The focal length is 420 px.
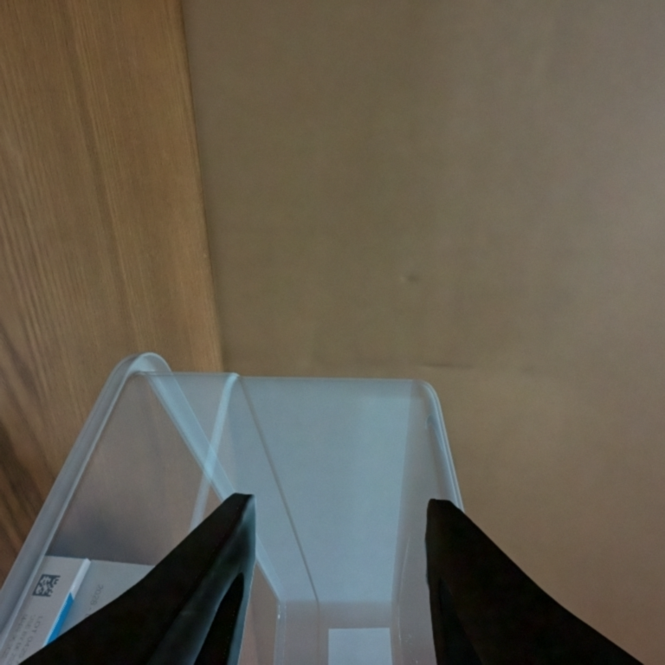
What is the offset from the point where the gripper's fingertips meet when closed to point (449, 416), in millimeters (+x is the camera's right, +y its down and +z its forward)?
(136, 57, 404)

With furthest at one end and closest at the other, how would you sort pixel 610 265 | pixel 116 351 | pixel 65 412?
pixel 610 265 > pixel 116 351 > pixel 65 412

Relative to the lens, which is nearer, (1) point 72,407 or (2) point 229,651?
(2) point 229,651

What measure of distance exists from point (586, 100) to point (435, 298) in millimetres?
220

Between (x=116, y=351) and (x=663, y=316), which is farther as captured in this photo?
(x=663, y=316)

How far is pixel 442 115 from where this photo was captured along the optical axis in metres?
0.391

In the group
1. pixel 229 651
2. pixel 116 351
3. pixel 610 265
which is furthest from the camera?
pixel 610 265

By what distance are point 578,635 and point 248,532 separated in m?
0.058

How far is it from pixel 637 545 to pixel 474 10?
63.9cm

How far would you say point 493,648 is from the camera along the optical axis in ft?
0.169

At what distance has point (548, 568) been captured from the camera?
563 millimetres

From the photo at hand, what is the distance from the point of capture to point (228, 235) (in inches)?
17.37

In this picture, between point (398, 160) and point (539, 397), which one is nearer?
point (398, 160)

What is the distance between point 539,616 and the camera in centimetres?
5.0

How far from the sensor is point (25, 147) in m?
0.213

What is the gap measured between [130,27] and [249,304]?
254mm

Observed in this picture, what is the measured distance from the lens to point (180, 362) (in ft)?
1.264

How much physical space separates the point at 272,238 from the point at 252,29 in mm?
184

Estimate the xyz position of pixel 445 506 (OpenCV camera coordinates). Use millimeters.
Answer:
(23, 36, 87)

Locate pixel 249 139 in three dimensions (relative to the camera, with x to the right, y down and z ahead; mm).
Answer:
(-80, -187, 409)

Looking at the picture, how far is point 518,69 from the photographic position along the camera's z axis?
0.374 meters

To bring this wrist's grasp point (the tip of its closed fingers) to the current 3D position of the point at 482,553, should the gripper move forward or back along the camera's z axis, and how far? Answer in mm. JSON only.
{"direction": "back", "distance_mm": 25}

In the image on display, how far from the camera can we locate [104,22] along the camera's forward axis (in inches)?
10.69

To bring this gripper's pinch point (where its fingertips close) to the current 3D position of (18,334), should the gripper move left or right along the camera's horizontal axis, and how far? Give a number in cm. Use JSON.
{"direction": "left", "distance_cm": 15.9}

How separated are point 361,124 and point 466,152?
0.103 m

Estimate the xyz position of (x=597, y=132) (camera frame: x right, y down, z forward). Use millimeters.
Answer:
(244, -184, 386)

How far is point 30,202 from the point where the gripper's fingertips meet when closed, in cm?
22.9
